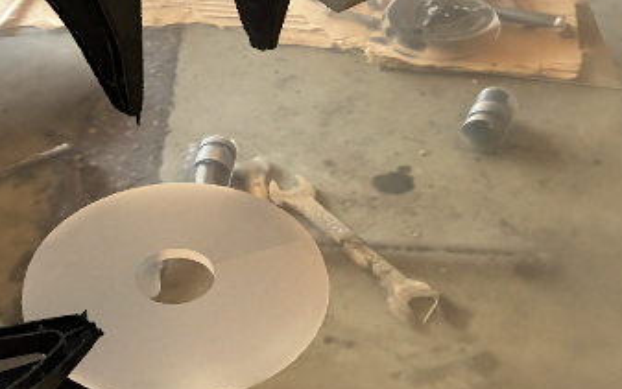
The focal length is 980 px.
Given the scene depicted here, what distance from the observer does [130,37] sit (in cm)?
31.4

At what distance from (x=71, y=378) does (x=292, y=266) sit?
9.9 cm

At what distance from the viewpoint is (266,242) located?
40.3 centimetres

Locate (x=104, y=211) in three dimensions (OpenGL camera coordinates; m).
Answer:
(-0.089, -0.007, -0.415)

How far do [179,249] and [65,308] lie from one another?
0.054m

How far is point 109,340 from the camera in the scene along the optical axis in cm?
35.7

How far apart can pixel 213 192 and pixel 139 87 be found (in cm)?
10.2

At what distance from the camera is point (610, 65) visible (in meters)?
0.709

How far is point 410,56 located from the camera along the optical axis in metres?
0.719

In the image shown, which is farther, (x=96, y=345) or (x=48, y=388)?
(x=96, y=345)

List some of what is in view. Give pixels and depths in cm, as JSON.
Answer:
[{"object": "steel socket", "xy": [495, 122], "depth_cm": 62.4}, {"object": "round grey metal cover", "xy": [443, 23], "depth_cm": 73.0}, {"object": "open end spanner", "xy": [410, 305], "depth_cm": 51.6}, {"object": "white pressure plate", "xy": [222, 351], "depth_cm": 35.6}]

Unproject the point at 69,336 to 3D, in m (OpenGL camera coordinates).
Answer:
(-0.088, -0.052, -0.352)

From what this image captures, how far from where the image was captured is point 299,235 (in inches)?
16.05

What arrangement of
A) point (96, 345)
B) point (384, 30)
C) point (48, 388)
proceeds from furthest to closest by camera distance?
point (384, 30) > point (96, 345) > point (48, 388)

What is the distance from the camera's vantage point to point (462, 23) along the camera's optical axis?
730mm

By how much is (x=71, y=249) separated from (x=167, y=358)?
2.88 inches

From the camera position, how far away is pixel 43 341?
350 mm

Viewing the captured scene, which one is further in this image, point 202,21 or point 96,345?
point 202,21
